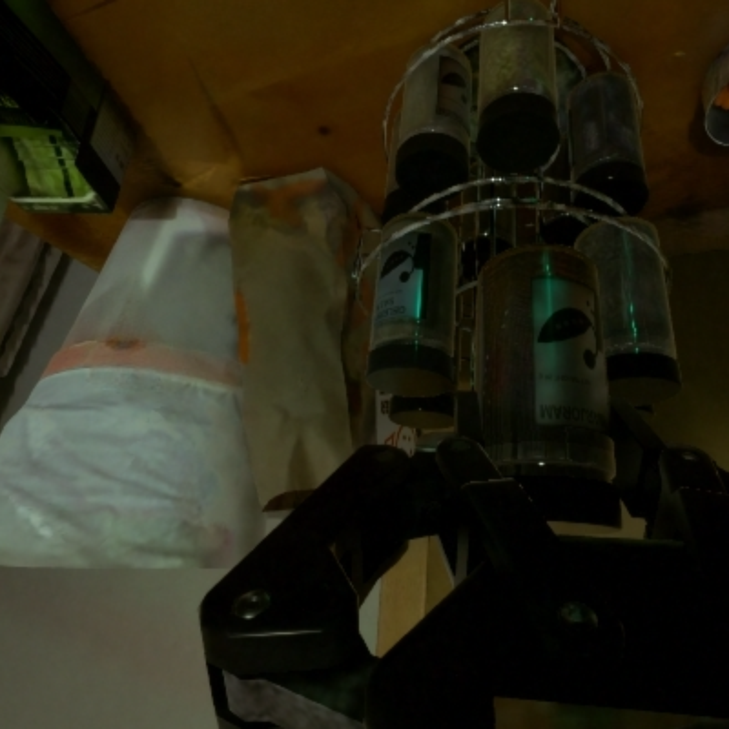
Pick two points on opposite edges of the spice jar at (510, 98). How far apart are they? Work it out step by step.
Physical size ≈ 4.2 cm
Edges: (477, 98), (557, 98)
Size in pixels = 557 − 477 = 80 px
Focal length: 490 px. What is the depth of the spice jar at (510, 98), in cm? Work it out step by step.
Depth = focal length × physical size ÷ size in pixels = 490 × 4.2 ÷ 80 = 25.7 cm
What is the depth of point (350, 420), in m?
0.364
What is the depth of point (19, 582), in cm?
74.8
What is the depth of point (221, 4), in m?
0.308
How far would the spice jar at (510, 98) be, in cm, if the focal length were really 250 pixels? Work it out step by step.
Depth = focal length × physical size ÷ size in pixels = 250 × 4.2 ÷ 80 = 13.1 cm
